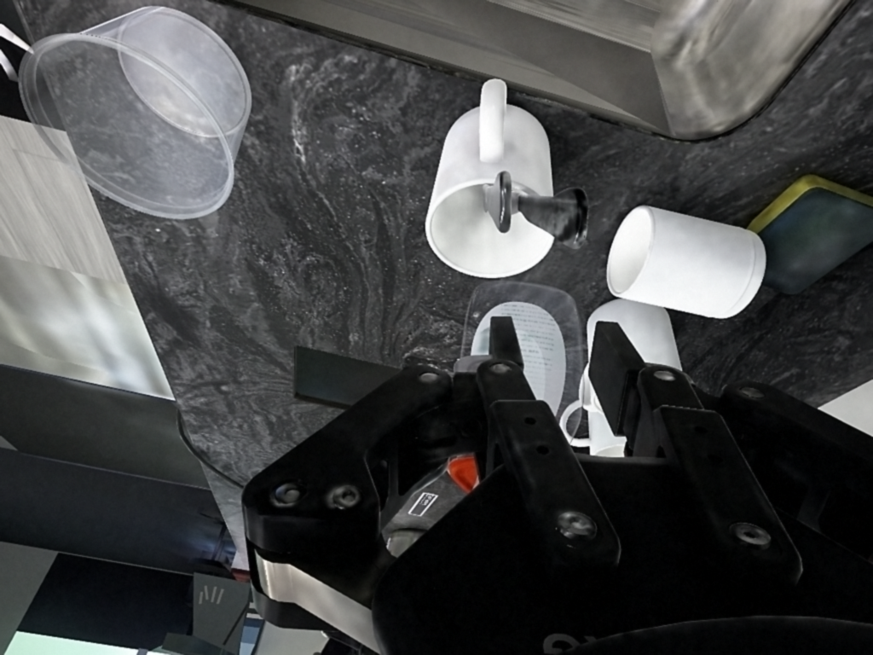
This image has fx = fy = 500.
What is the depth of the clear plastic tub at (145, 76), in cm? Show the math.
Physical span ≈ 12.2 cm
Edges: (109, 197), (154, 6)
Apparent span = √((154 − 109)² + (197 − 6)²) = 196 px
Distance = focal length × physical span ÷ apparent span = 500 × 12.2 ÷ 196 = 31.1 cm
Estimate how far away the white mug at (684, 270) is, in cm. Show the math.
Physical span ≈ 6.7 cm
Edges: (676, 309), (697, 217)
Apparent span = √((697 − 676)² + (309 − 217)²) = 94 px
Distance = focal length × physical span ÷ apparent span = 500 × 6.7 ÷ 94 = 35.6 cm
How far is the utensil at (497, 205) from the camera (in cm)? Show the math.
Physical span ≈ 1.8 cm
Edges: (497, 176), (497, 227)
Apparent span = 227 − 176 = 51 px
Distance = focal length × physical span ÷ apparent span = 500 × 1.8 ÷ 51 = 17.6 cm
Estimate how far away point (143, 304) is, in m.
0.563
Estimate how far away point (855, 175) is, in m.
0.339
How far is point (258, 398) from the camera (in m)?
0.718
